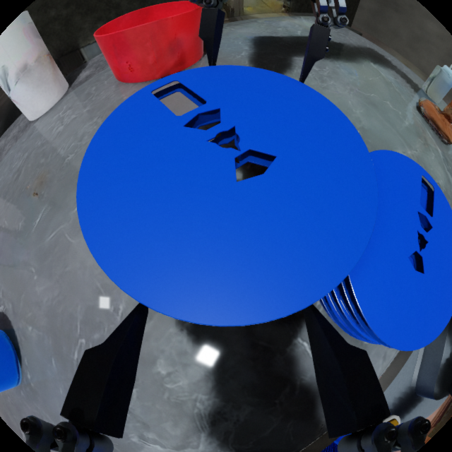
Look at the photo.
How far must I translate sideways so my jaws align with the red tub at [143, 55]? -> Left: 121mm.
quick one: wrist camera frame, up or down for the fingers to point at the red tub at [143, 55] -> Up.
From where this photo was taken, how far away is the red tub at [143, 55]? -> 206mm.
